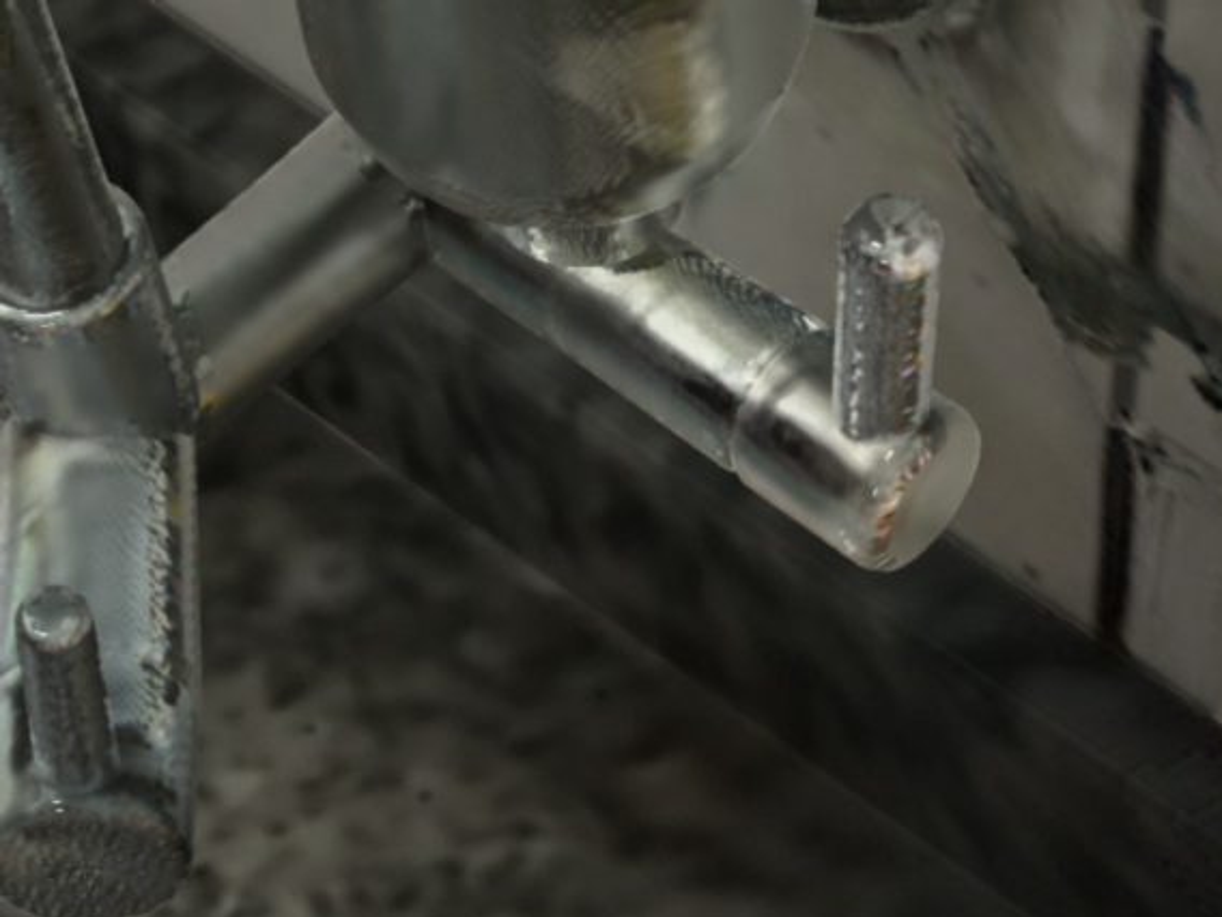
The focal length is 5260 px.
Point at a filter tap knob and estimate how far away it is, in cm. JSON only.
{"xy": [870, 401], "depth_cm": 60.7}
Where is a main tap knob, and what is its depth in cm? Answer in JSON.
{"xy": [65, 797], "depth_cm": 58.8}
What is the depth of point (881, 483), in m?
0.613
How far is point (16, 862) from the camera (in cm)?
59.4
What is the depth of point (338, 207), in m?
0.641
